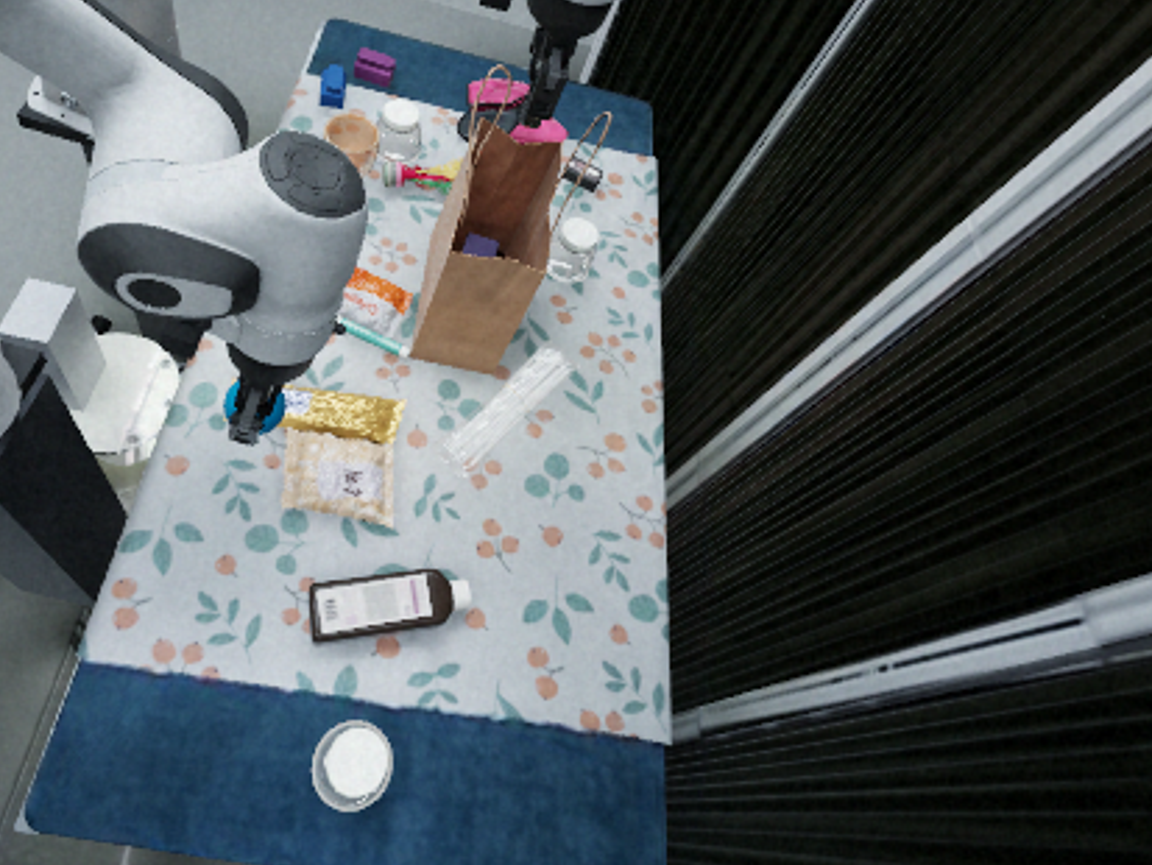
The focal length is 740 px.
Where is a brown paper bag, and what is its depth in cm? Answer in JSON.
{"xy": [489, 319], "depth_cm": 88.0}
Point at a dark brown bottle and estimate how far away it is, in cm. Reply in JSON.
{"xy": [358, 620], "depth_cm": 74.2}
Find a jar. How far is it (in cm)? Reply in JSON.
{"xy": [322, 782], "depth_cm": 66.2}
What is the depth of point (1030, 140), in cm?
72.8
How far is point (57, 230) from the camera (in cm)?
178.0
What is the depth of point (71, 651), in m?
1.336
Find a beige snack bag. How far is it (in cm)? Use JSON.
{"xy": [361, 470], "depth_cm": 83.6}
